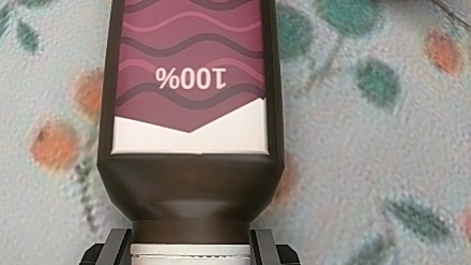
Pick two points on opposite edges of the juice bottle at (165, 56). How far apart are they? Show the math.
Physical span ≈ 5.3 cm
Edge pixels: (104, 56), (279, 56)
Apparent span = 279 − 104 = 175 px
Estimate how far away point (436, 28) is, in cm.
17.1
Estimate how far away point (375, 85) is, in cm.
16.4
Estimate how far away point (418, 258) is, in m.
0.15
